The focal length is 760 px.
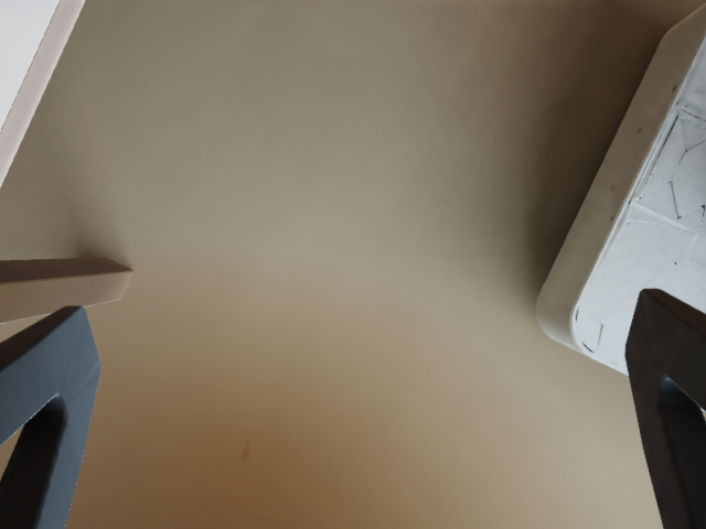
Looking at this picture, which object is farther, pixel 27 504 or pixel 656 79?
pixel 656 79

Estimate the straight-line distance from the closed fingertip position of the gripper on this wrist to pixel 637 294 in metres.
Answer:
0.84

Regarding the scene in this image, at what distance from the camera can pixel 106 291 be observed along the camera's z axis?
1.06 meters

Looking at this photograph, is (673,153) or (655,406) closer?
(655,406)

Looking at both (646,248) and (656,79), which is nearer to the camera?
(646,248)

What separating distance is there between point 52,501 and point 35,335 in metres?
0.03

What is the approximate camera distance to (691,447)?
10.8cm

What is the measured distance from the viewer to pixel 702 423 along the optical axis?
110mm

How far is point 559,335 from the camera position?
0.97 m

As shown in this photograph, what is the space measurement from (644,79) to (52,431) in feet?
3.57

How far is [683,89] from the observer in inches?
35.14

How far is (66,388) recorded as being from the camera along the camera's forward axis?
11.6 cm

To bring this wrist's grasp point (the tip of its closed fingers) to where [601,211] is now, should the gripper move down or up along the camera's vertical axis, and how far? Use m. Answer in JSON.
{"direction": "up", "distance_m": 0.079}

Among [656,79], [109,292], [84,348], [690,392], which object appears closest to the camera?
[690,392]

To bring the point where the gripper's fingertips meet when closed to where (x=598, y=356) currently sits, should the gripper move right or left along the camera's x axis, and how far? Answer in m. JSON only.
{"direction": "right", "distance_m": 0.291}

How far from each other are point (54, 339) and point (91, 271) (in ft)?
3.03

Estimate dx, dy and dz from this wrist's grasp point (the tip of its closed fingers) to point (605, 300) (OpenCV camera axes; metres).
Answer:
(0.298, 0.032, 0.772)

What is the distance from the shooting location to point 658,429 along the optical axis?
11.2cm

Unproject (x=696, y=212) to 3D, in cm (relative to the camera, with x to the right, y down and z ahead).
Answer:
(40.8, -6.2, 89.3)

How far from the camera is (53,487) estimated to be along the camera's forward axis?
0.367 feet

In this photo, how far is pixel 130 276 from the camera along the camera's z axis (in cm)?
113.9

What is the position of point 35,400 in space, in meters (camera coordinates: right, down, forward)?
(-0.044, 0.019, 0.105)

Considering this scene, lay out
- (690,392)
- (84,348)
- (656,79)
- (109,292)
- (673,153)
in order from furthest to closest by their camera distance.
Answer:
(109,292), (656,79), (673,153), (84,348), (690,392)

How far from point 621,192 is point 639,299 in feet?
2.80

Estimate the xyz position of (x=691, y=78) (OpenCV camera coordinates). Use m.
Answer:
(0.400, -0.220, 0.891)

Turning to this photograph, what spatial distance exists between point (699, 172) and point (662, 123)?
2.86 inches

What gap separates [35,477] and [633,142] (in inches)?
38.05
